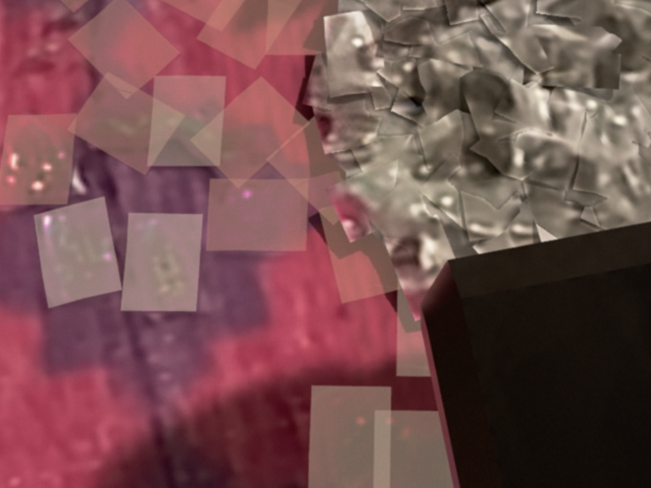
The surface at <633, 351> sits 15 cm from the camera.
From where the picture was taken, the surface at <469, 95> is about 27 cm away.
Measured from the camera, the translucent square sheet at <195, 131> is 30 cm away.
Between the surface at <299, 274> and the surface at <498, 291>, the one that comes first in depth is the surface at <498, 291>.
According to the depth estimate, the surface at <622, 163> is 26 cm from the camera.
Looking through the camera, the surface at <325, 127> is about 29 cm away.
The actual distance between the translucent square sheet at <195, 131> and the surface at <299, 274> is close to 5 cm.
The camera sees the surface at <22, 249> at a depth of 29 cm.
